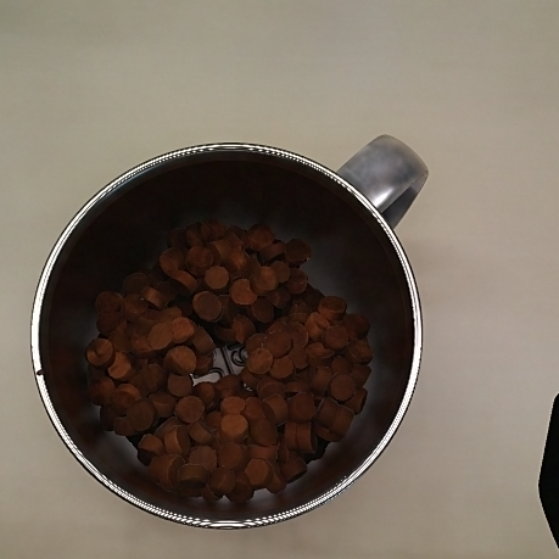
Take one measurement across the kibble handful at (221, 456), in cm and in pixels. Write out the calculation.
Physical size ≈ 2.9 cm
Edges: (176, 406), (254, 492)
Size in pixels = √((254 − 176)² + (492 − 406)²) = 116 px
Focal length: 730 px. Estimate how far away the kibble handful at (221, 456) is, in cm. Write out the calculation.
Depth = focal length × physical size / size in pixels = 730 × 2.9 / 116 = 18.2 cm
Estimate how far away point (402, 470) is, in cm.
22.7
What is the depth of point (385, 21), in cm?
26.2
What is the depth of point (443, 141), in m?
0.252
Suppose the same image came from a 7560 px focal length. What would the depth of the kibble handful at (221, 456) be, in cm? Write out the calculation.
Depth = focal length × physical size / size in pixels = 7560 × 2.9 / 116 = 189.0 cm
